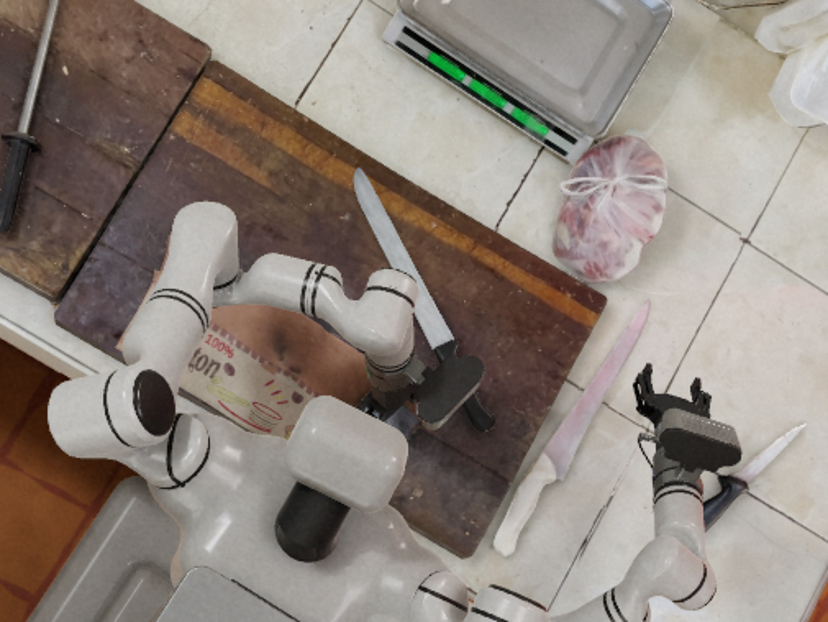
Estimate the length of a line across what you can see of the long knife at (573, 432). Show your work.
Actual span ≈ 37.2 cm
Opposite edges: (495, 548), (642, 332)
Span in the image = √((642 − 495)² + (548 − 332)²) = 261 px
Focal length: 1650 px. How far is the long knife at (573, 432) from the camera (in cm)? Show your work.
Distance = focal length × actual span ÷ span in the image = 1650 × 37.2 ÷ 261 = 235.2 cm
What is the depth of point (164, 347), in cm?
168.5
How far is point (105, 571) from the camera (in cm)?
265.9
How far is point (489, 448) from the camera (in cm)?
218.2
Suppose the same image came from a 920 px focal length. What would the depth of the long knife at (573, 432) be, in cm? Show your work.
Distance = focal length × actual span ÷ span in the image = 920 × 37.2 ÷ 261 = 131.1 cm
